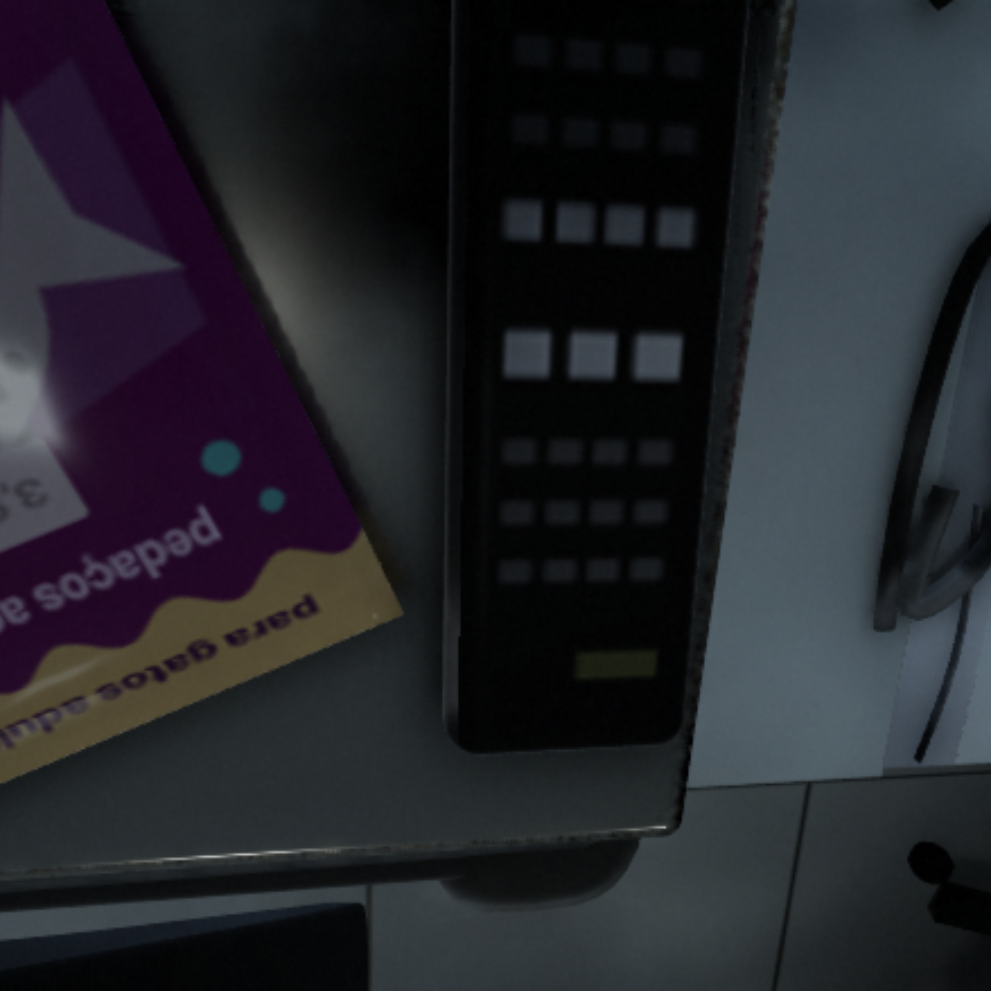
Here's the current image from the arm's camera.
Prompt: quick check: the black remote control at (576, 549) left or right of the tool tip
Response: Left

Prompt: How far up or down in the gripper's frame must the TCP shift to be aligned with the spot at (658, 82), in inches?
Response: 3.5in up

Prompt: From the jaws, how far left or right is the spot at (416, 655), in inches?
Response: 1.7in left

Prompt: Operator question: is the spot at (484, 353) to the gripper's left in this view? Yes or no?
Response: Yes

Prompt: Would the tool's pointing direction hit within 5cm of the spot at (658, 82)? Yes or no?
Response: No

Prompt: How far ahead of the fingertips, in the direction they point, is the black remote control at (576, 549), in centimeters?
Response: Approx. 11.4cm

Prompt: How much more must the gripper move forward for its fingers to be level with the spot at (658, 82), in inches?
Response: Approx. 3.8in

